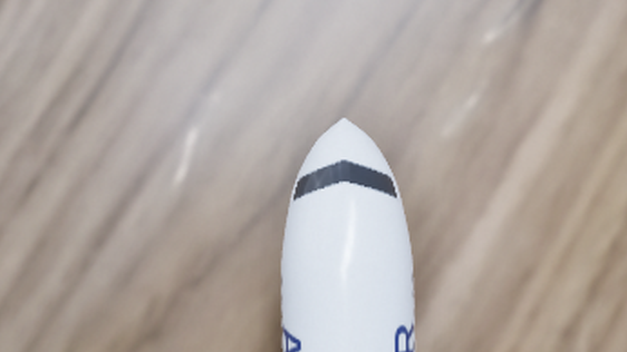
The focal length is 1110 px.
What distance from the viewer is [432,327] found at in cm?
16.8

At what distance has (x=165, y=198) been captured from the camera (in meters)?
0.17

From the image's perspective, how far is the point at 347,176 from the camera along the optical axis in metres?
0.15

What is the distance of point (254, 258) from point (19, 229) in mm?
36

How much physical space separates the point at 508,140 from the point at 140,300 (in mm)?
61

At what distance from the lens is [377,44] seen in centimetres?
17.0

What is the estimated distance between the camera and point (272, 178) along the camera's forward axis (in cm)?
17.0

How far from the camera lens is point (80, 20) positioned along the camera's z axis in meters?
0.17

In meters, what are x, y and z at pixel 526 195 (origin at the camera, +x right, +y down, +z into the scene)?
(0.033, 0.003, 0.168)

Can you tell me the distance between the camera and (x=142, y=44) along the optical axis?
0.17 meters

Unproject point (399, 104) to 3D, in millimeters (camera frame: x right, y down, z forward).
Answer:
(13, -11, 170)

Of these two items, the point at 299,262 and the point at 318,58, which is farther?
the point at 318,58

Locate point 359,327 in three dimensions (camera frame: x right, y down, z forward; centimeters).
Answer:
(0.6, 2.0, 14.4)

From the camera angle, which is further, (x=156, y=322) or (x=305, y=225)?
(x=156, y=322)

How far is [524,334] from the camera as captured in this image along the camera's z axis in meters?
0.17

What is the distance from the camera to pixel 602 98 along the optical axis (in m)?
0.17

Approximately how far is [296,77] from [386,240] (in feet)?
0.12

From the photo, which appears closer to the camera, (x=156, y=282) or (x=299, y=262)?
(x=299, y=262)

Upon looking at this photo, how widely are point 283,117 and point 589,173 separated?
0.157 ft

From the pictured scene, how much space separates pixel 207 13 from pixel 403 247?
50mm
